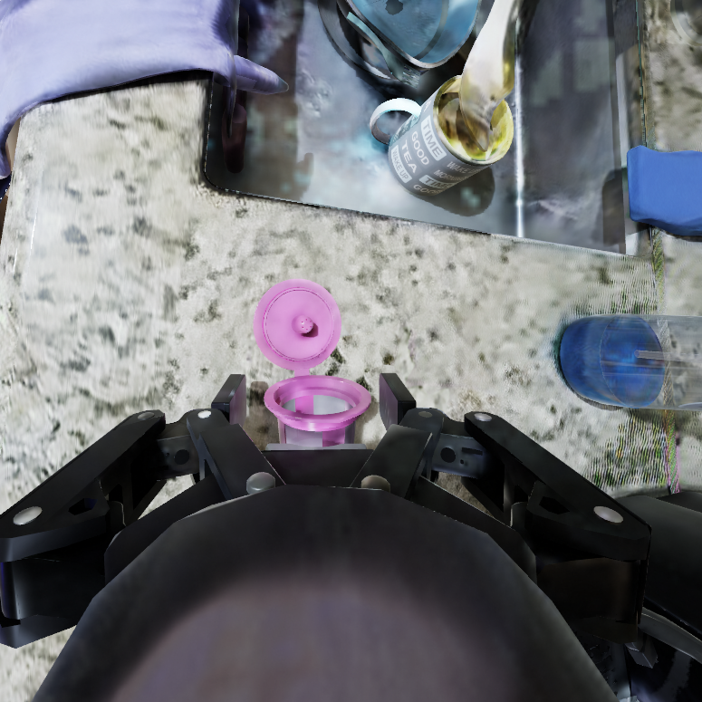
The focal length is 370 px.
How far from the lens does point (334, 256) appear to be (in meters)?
0.21

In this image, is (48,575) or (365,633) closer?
(365,633)

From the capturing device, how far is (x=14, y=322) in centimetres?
15.1

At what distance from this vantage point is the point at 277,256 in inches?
7.80

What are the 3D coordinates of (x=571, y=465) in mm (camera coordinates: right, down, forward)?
(148, 69, 296)

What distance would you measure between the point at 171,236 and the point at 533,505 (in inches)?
7.20

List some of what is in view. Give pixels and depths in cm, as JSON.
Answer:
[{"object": "blue kitchen sponge", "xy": [657, 199], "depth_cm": 30.9}, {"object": "pink container", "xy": [311, 325], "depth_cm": 19.2}, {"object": "wooden spatula", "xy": [493, 69], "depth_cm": 28.3}, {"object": "blue bowl", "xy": [413, 8], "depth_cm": 36.4}]

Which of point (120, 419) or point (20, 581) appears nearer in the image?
point (20, 581)

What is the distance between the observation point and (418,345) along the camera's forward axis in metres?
0.24

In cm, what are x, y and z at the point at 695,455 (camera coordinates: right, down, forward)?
(27.0, 7.1, 35.1)

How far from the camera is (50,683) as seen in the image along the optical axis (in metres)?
0.04

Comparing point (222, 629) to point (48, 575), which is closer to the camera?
point (222, 629)

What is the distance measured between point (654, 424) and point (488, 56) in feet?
1.06

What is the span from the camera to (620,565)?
9.0 centimetres

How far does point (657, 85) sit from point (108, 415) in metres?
0.50

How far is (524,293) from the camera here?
0.896 ft

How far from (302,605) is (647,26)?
509 mm

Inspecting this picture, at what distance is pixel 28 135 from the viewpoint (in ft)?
0.47
